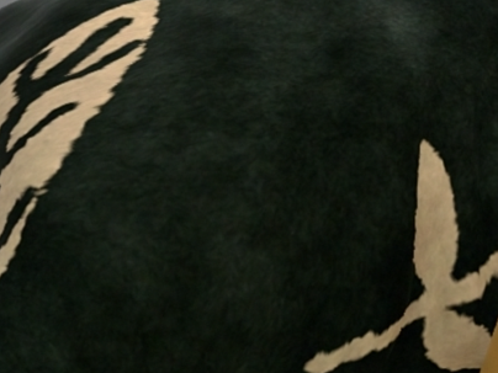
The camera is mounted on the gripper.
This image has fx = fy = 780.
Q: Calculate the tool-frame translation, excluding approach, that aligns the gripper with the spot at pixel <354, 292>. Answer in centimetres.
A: Shift 6.3 cm to the right and 8.3 cm down.
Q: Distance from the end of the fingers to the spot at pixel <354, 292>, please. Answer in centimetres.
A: Estimated at 20.0 cm.
